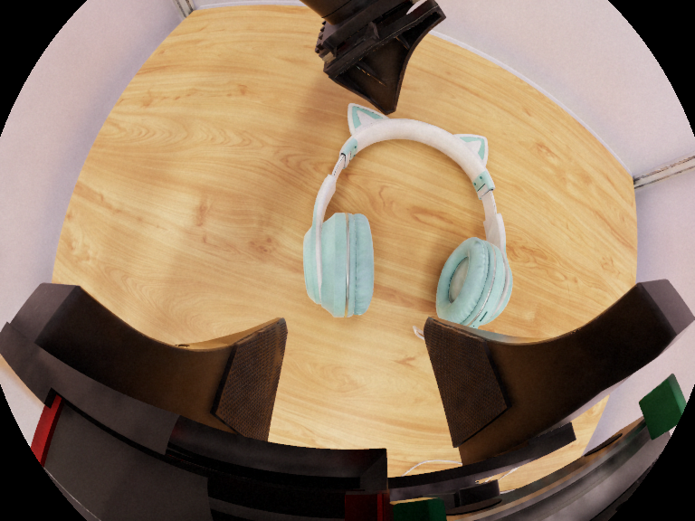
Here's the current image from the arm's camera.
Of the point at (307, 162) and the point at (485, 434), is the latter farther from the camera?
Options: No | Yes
No
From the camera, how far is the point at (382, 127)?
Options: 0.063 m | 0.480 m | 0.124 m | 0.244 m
0.244 m
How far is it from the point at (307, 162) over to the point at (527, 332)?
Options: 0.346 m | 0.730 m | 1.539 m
0.346 m
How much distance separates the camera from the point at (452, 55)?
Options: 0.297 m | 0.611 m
0.297 m
